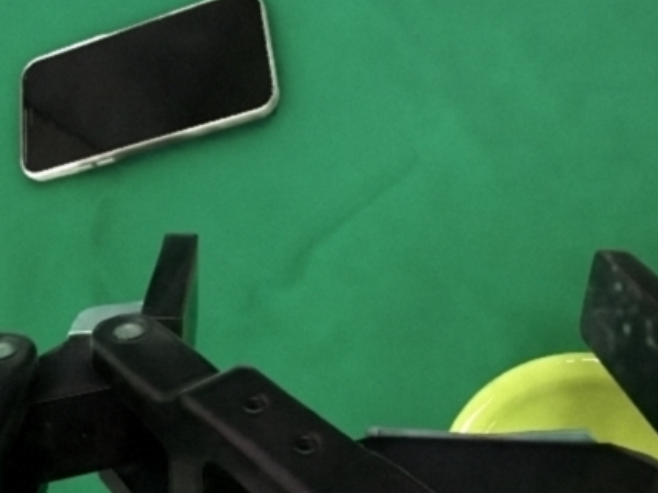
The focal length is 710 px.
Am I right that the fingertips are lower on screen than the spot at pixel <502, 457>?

No.

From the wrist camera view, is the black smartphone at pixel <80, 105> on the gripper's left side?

Yes

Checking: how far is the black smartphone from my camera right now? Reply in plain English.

In this image, the depth of the black smartphone is roughly 0.386 m.

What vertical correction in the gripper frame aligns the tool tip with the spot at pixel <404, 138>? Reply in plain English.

The gripper's vertical error to the spot at pixel <404, 138>, expressed in its own frame, is 0.019 m down.

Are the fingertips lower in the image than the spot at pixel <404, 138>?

Yes.

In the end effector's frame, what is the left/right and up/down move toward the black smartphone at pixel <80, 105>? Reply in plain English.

The in-plane displacement from the gripper axis to the black smartphone at pixel <80, 105> amounts to 0.124 m left and 0.020 m down.

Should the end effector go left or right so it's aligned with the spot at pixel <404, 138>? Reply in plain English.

With respect to the fingers, the spot at pixel <404, 138> is located on the right.

